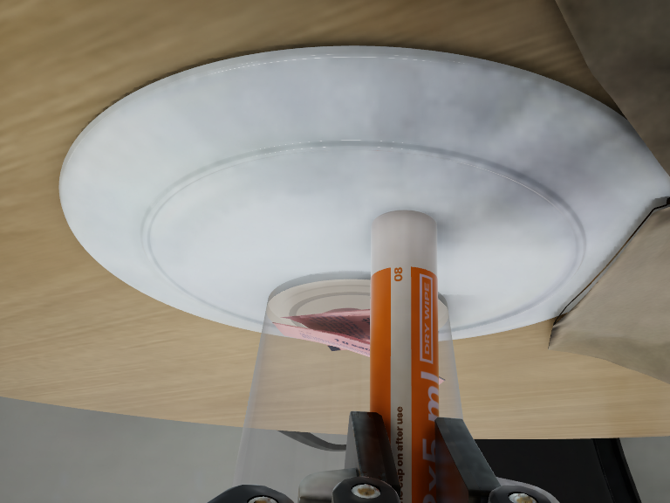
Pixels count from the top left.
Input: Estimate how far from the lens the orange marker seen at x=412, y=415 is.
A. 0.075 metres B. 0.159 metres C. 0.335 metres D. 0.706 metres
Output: B.
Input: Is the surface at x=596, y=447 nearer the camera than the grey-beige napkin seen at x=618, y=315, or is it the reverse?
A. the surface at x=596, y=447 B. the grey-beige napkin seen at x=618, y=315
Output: B.
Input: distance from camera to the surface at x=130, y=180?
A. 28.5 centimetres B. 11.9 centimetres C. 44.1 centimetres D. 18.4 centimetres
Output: D.
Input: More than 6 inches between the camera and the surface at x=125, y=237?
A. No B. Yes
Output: B.
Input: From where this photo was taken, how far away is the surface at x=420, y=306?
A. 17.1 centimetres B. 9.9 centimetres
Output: A.
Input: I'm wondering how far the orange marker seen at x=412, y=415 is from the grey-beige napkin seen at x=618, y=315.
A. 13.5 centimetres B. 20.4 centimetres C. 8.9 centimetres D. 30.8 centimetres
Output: A.
